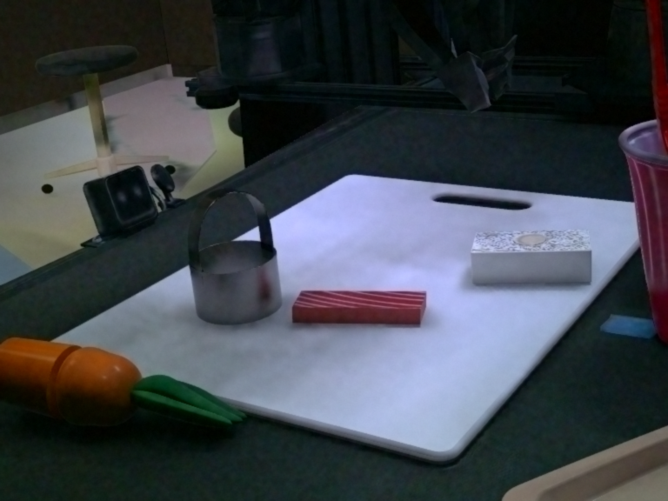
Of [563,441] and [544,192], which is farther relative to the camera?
[544,192]

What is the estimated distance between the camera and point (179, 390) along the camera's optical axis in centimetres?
50.3

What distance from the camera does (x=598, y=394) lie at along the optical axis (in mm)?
508

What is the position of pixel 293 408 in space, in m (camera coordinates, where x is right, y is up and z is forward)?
(-0.020, -0.080, 0.510)

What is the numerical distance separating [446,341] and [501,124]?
49.3 cm

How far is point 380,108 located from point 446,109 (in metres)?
0.078

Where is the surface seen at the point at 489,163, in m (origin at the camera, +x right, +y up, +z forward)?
(0.137, 0.077, 0.891)

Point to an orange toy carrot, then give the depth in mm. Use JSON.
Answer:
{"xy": [94, 377], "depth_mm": 502}

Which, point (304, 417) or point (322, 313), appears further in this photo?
point (322, 313)

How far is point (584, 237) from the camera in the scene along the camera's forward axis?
0.629 meters

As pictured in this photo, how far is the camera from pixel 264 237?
633mm

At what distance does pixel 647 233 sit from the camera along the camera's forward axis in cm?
52.7

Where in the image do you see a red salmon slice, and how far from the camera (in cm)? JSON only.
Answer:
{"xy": [345, 302], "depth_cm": 59.8}

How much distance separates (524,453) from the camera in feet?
1.524

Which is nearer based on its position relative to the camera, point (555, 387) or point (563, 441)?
point (563, 441)

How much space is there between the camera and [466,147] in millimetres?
947

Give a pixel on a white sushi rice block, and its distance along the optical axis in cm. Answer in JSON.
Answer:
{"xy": [552, 258], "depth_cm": 61.5}

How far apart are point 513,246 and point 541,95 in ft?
1.475

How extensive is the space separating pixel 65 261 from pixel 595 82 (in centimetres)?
54.2

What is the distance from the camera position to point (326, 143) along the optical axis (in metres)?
1.008
